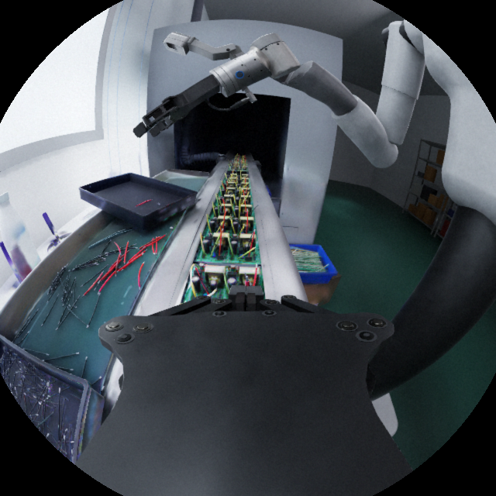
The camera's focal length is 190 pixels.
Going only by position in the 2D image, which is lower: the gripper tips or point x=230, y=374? Point x=230, y=374 is lower in the 2D image.
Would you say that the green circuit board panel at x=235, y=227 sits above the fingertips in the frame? Yes.
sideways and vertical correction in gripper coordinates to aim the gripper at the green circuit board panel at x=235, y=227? Move the gripper 22 millimeters left and 45 millimeters up.
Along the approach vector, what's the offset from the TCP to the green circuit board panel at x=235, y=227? Close to 222 millimeters.
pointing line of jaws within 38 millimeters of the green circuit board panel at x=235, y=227 No
